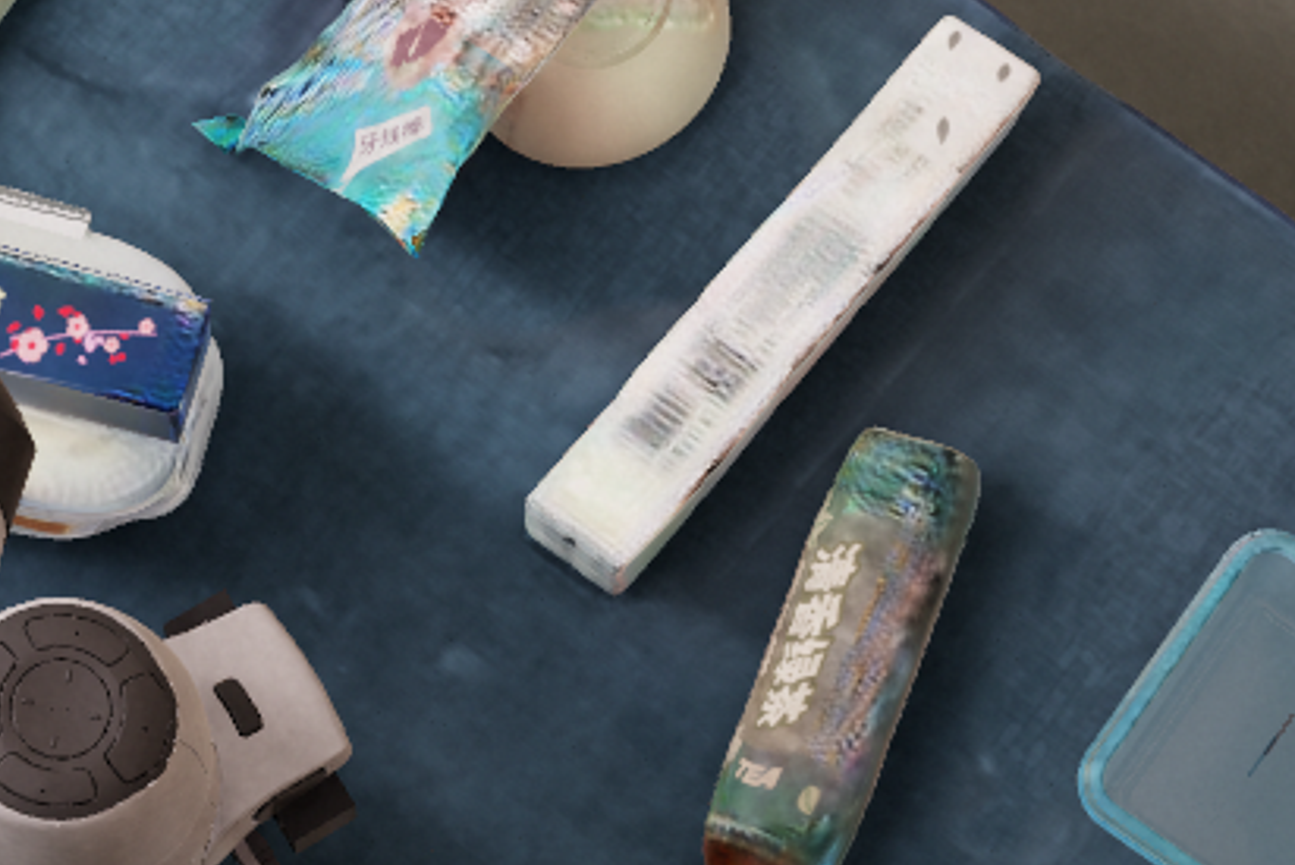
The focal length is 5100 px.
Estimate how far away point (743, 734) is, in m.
2.04
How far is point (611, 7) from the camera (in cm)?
211.1
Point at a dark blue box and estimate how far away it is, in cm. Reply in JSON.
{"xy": [99, 375], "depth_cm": 195.9}
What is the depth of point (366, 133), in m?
2.05
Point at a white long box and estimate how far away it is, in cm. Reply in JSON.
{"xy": [636, 457], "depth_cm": 204.4}
